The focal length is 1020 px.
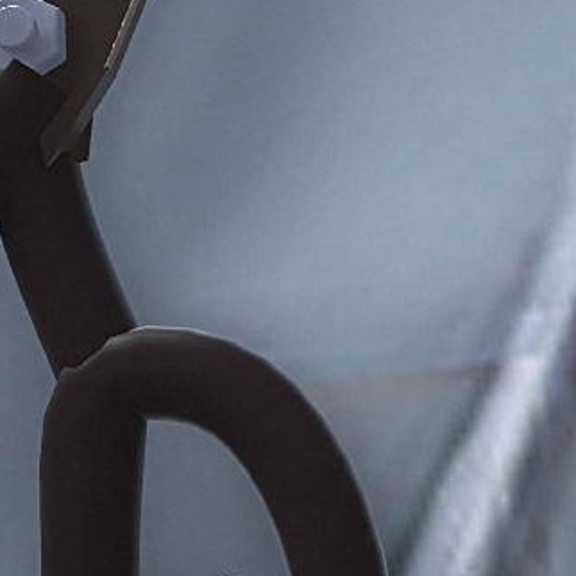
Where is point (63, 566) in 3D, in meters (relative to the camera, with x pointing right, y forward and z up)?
(-0.027, 0.128, -0.033)

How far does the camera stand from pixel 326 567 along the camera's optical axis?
0.125m

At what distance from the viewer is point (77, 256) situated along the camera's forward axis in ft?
0.449

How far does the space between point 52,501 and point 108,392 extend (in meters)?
0.015

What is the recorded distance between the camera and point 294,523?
127 mm

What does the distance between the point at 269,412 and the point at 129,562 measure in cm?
2.5

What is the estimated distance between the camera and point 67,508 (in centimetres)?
12.9

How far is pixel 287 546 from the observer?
12.8 centimetres

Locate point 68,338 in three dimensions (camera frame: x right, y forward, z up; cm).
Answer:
(-2.8, 13.4, -0.6)

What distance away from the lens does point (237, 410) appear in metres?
0.129

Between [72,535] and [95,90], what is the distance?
5.8 cm

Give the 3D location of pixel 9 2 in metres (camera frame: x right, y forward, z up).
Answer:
(-0.037, 0.140, 0.038)

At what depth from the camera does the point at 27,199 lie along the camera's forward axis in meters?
0.138

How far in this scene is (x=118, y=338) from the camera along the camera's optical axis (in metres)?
0.134

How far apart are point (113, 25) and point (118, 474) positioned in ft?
0.198

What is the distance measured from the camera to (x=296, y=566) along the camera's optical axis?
0.417ft
